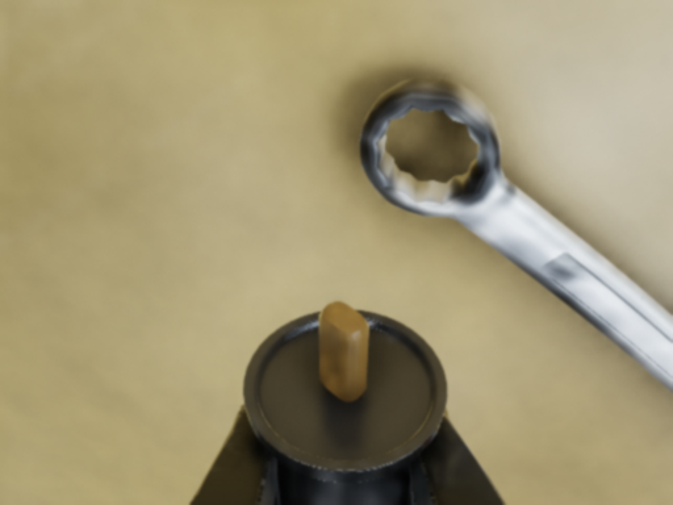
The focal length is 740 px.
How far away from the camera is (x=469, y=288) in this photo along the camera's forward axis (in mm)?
155

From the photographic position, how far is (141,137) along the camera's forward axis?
0.450 ft

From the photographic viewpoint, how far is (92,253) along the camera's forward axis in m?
0.153

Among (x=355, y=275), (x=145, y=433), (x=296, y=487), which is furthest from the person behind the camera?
(x=145, y=433)

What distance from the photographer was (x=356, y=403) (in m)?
0.102

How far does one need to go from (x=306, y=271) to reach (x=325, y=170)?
0.024 meters

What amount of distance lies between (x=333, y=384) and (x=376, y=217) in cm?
5.2

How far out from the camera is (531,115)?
5.19 inches

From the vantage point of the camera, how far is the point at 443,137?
135 mm

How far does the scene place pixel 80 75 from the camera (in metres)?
0.131

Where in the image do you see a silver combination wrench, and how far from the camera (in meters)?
(590, 293), 0.140 meters

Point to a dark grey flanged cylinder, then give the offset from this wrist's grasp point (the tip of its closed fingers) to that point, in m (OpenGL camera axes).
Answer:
(321, 370), offset (-0.003, 0.011, 0.015)

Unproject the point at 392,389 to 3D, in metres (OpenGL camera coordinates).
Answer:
(0.008, -0.019, -0.103)

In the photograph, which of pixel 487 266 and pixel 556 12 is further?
pixel 487 266

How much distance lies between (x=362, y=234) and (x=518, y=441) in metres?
0.071

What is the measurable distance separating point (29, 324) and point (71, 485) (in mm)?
57

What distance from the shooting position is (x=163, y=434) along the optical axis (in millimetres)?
184

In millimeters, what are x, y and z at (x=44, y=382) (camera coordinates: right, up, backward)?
(-69, -31, -175)

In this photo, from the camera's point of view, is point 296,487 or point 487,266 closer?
point 296,487
